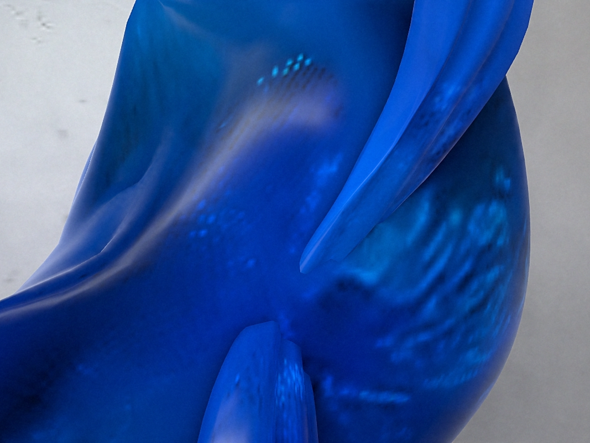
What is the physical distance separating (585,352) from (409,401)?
0.721 feet

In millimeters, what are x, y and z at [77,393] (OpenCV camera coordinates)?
(-37, 30, 75)

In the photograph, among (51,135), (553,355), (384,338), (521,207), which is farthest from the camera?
(553,355)

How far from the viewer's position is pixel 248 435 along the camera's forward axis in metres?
0.065

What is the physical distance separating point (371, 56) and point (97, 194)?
0.068 m

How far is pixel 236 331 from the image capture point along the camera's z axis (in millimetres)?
81

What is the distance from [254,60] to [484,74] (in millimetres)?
43

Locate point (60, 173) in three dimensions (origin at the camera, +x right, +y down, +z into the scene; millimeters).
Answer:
(-130, -26, 240)

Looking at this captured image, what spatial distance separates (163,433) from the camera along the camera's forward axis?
0.079 m

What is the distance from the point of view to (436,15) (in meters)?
0.072

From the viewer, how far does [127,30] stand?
0.100 meters

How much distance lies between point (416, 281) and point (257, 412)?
0.044 meters

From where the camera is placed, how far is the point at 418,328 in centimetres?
9.6

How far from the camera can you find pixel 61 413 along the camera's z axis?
75mm

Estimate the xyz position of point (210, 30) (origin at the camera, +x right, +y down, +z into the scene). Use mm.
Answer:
(-18, -41, 94)

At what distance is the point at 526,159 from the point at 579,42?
0.081m

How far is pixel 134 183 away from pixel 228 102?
3.0 cm

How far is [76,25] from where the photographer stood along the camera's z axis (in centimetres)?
24.6

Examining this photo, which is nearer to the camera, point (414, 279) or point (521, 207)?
point (414, 279)

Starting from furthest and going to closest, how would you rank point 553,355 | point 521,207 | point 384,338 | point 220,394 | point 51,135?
point 553,355 → point 51,135 → point 521,207 → point 384,338 → point 220,394

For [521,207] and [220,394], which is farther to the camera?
[521,207]

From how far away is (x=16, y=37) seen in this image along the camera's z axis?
24.3 centimetres

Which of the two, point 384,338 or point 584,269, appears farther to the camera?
point 584,269
